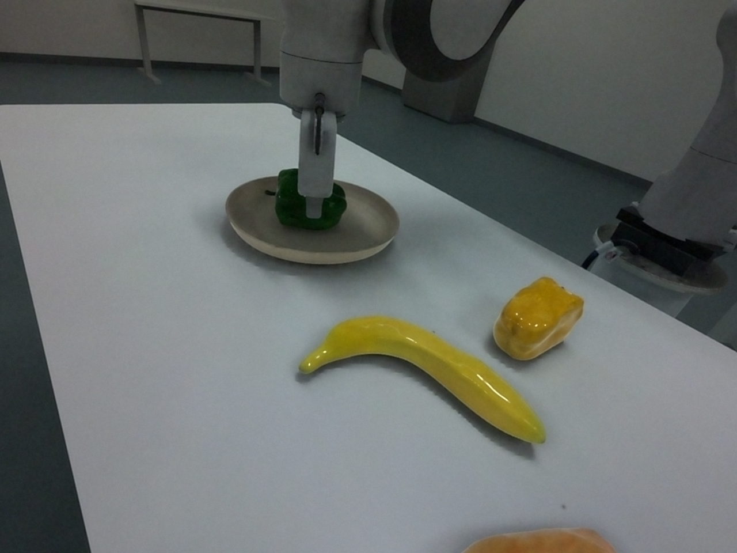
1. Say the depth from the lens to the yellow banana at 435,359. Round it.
Estimated at 0.33 m.
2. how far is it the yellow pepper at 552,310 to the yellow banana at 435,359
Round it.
I get 0.13 m.
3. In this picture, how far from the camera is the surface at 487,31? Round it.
Looks like 0.33 m.
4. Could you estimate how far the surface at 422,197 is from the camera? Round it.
I'd estimate 0.68 m.
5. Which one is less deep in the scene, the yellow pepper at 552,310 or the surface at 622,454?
The surface at 622,454 sits closer.
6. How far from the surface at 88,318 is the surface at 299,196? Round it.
The distance is about 0.25 m.
